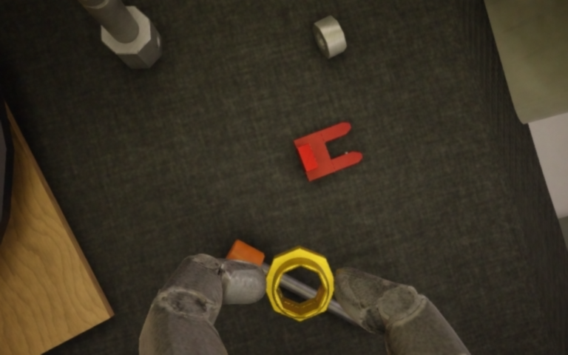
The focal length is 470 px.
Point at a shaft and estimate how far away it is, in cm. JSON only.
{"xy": [140, 38], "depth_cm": 26.7}
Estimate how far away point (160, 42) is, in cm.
29.7
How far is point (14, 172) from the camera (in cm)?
28.4
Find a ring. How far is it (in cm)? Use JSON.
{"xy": [332, 35], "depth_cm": 28.2}
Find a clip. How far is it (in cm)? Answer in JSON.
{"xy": [309, 154], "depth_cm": 28.2}
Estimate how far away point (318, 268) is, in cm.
16.9
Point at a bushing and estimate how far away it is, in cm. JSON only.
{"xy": [311, 263], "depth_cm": 16.9}
